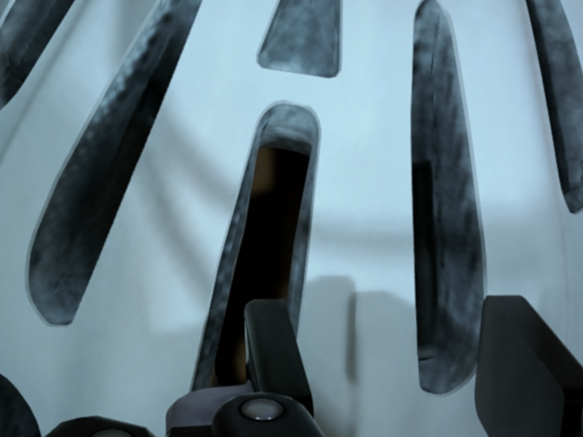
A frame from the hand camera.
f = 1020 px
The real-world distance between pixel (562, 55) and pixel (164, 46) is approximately 9 cm.
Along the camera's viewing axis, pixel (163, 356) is 21 cm out.
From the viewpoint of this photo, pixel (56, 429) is 12 cm away.
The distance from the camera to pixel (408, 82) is 20 cm.
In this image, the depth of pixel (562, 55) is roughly 23 cm.
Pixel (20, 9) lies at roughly 22 cm from the camera.
